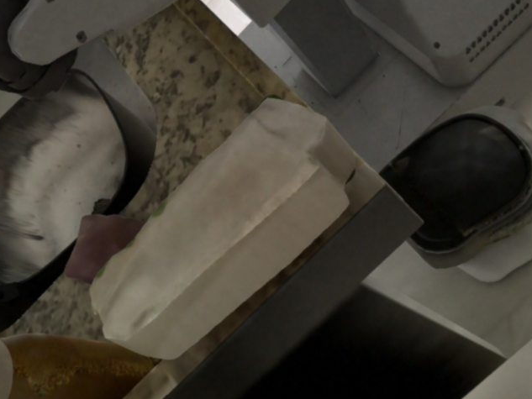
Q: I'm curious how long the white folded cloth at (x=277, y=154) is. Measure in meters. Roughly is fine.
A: 0.18 metres
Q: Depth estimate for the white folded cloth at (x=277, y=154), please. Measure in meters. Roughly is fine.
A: 0.35 metres
